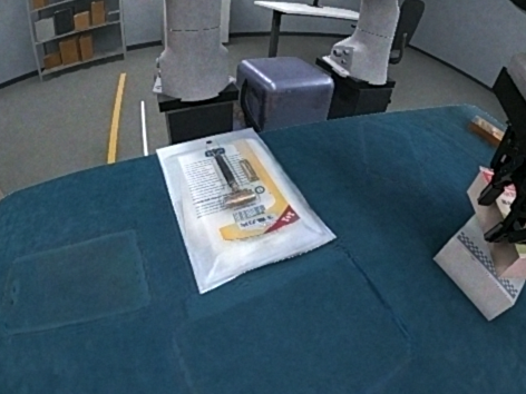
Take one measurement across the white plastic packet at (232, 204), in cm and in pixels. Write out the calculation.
Actual size ~ 16.2 cm
Opposite edges: (178, 221), (295, 185)
Apparent size = sqrt((295 - 178)**2 + (221 - 185)**2) = 122 px
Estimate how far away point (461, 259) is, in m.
0.262
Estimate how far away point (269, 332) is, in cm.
22.2
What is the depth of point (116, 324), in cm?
19.7
